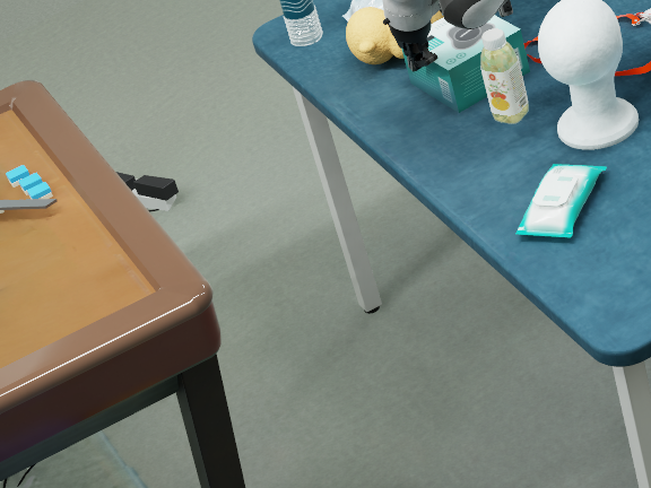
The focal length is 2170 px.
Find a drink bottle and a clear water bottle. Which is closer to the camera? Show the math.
Drink bottle: at (498, 70), depth: about 384.5 cm
Clear water bottle: at (304, 11), depth: about 425.0 cm
Comparison: 384.5 < 425.0
Answer: drink bottle
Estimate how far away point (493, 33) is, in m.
3.839
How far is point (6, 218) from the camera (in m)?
3.975
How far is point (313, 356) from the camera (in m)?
4.683
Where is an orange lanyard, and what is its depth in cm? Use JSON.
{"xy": [636, 70], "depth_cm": 395.8}
